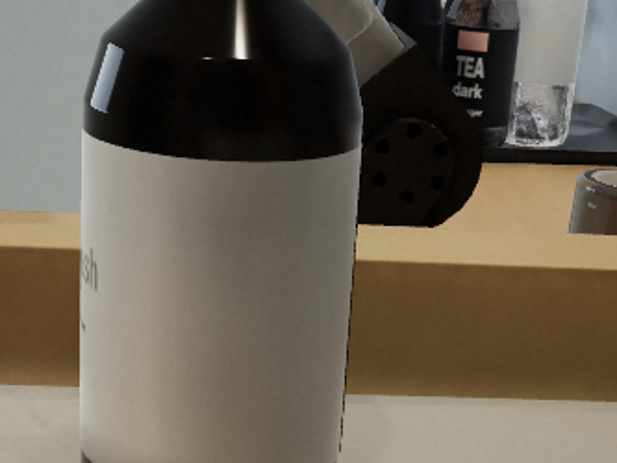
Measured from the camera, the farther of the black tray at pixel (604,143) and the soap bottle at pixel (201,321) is the black tray.
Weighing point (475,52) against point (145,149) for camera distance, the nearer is point (145,149).
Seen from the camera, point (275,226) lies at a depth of 0.272 m.
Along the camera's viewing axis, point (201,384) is 0.278 m out.
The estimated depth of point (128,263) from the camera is 0.276 m.
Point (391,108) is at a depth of 0.542 m.
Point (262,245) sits 0.272 m from the camera.
